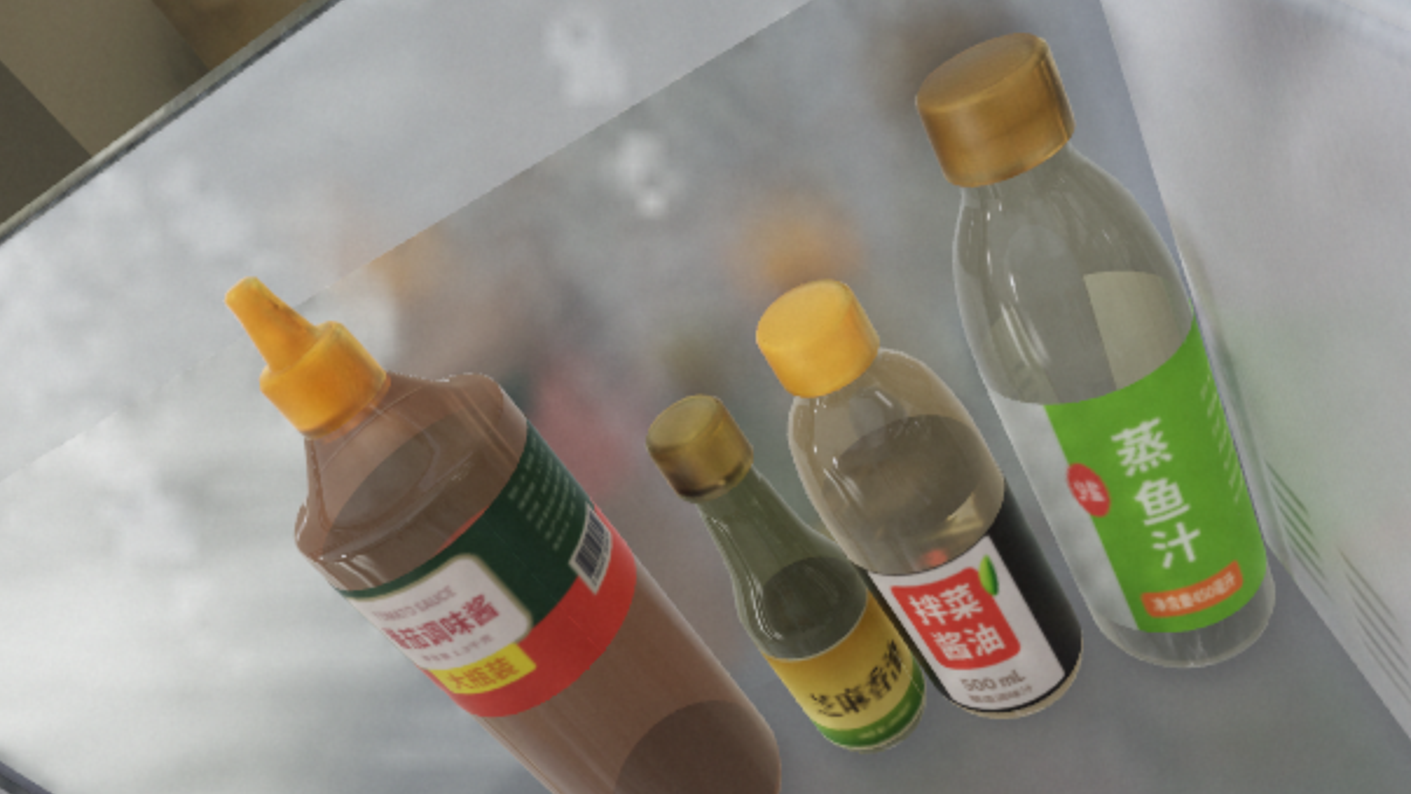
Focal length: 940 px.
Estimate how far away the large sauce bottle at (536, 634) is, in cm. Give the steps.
Physical size ≈ 7.9 cm
Opposite edges: (462, 709), (626, 544)
Size in pixels = √((626 − 462)² + (709 − 544)²) = 233 px
Depth = focal length × physical size ÷ size in pixels = 940 × 7.9 ÷ 233 = 31.9 cm
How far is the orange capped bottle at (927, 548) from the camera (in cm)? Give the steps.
Physical size ≈ 5.7 cm
Opposite edges: (866, 583), (1015, 498)
Size in pixels = √((1015 − 866)² + (583 − 498)²) = 172 px
Depth = focal length × physical size ÷ size in pixels = 940 × 5.7 ÷ 172 = 31.2 cm
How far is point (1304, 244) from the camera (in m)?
0.18
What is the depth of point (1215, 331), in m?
0.27
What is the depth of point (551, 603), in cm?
30.0
